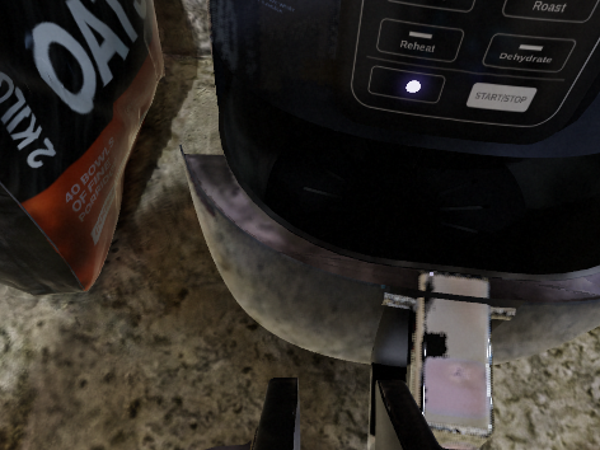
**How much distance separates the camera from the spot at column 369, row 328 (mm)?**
188 mm

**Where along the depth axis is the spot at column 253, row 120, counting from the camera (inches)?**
11.0 in

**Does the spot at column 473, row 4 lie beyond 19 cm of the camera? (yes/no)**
no

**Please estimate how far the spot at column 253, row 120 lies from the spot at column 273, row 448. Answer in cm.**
23.9 cm

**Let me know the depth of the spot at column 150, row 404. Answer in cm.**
29.0 cm

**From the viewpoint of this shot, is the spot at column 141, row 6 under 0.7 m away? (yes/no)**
yes

